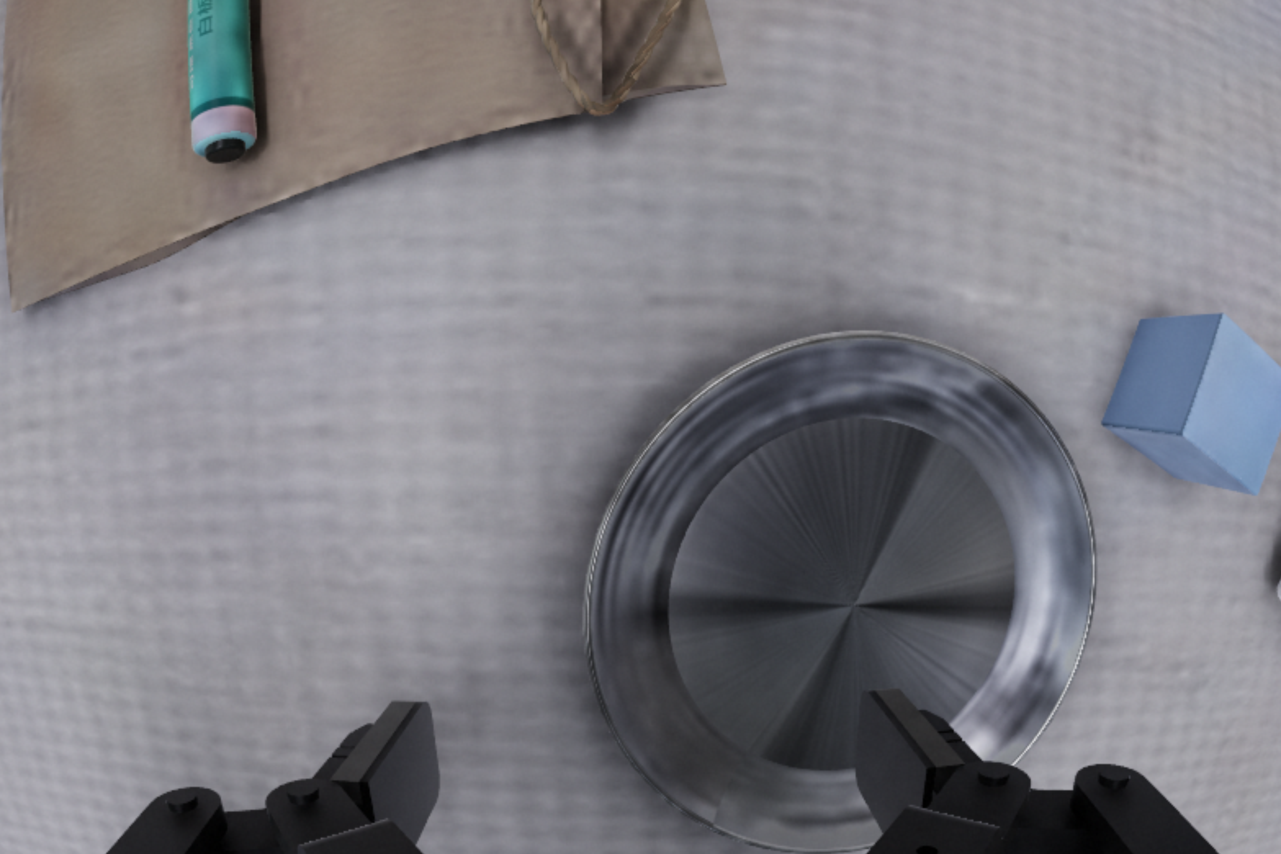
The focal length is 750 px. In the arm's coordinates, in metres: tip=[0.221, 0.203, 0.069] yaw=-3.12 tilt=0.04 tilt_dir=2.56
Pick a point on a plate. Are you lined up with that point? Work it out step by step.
Plate: at (802, 470)
Going straight down, the gripper lands at: (639, 666)
Error right in the image ≈ 0.041 m
Error up in the image ≈ 0.048 m
Image right, in the arm's axes = (cos(yaw), sin(yaw)) = (cos(-3.12), sin(-3.12)) = (-1.000, -0.022)
Image up, in the arm's axes = (-sin(yaw), cos(yaw)) = (0.022, -1.000)
Move = error right · image right + error up · image up = 0.041 · (-1.000, -0.022) + 0.048 · (0.022, -1.000) = (-0.040, -0.049) m
Goal = tip + move = (0.221, 0.203) + (-0.040, -0.049) = (0.181, 0.154) m
Length of the move = √((-0.040)² + (-0.049)²) = 0.063 m
Lined up (within 0.02 m)? 0.063 ≥ 0.02, so no
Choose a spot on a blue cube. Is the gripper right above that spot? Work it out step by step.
Blue cube: at (1239, 406)
Going straight down, the gripper lands at: (639, 666)
Error right in the image ≈ 0.150 m
Error up in the image ≈ 0.068 m
Image right, in the arm's axes = (cos(yaw), sin(yaw)) = (cos(-3.12), sin(-3.12)) = (-1.000, -0.022)
Image up, in the arm's axes = (-sin(yaw), cos(yaw)) = (0.022, -1.000)
Move = error right · image right + error up · image up = 0.150 · (-1.000, -0.022) + 0.068 · (0.022, -1.000) = (-0.149, -0.071) m
Goal = tip + move = (0.221, 0.203) + (-0.149, -0.071) = (0.072, 0.132) m
Length of the move = √((-0.149)² + (-0.071)²) = 0.165 m
Lined up (within 0.02 m)? 0.165 ≥ 0.02, so no
